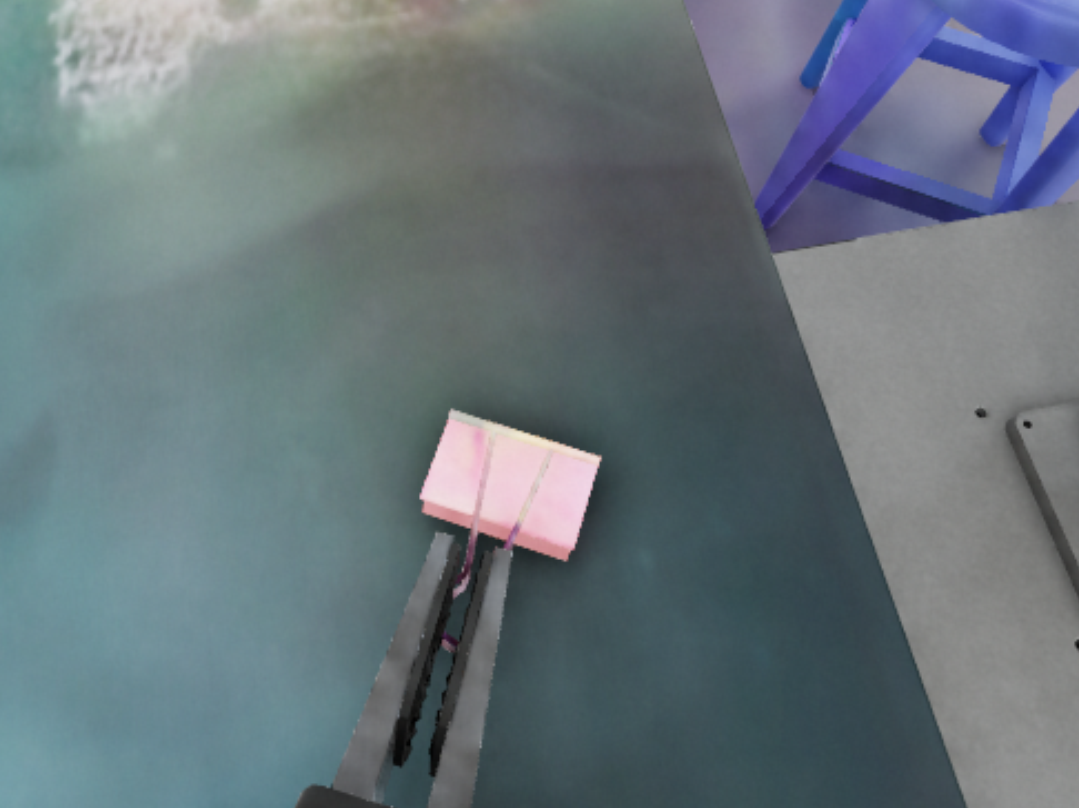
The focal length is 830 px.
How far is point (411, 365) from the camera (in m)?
0.26
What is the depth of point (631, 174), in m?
0.28
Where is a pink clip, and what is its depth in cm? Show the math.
Position in the image: (540, 509)
Opposite edges: (422, 492), (574, 541)
Size in pixels = √((574 − 422)² + (541 − 492)²) = 160 px
True size ≈ 4.2 cm
Depth = focal length × true size ÷ size in pixels = 830 × 4.2 ÷ 160 = 21.8 cm
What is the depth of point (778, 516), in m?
0.24
